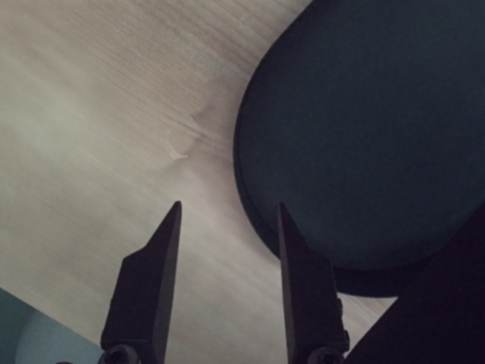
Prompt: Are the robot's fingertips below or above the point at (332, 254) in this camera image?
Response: above

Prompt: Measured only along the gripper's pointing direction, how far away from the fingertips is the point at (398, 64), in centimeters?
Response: 8.8

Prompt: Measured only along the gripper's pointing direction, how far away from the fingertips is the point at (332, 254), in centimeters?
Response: 4.5

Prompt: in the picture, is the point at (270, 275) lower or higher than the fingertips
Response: lower

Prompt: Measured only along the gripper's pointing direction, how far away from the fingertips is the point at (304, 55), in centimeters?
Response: 9.0

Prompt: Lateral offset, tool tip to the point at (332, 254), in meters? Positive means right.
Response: +0.057

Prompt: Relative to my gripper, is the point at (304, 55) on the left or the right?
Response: right

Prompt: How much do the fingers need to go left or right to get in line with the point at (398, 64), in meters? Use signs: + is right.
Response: +0.085

